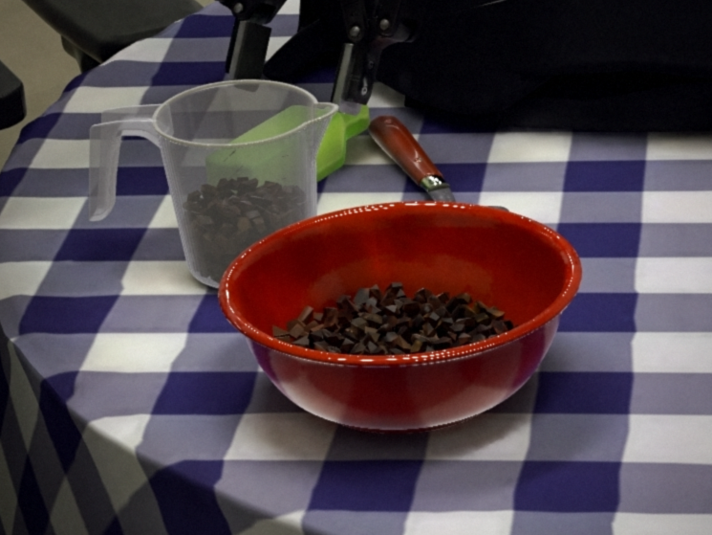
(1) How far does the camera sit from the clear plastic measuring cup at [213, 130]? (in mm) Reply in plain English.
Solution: About 1285 millimetres from the camera.
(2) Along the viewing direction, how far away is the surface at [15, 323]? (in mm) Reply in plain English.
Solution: 1245 millimetres, roughly.
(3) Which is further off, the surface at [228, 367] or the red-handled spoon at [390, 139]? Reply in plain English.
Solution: The red-handled spoon at [390, 139] sits farther back.
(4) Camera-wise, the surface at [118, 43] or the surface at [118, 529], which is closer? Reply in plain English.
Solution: The surface at [118, 529] is closer to the camera.
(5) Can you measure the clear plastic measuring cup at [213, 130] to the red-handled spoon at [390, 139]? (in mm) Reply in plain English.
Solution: Around 141 millimetres.
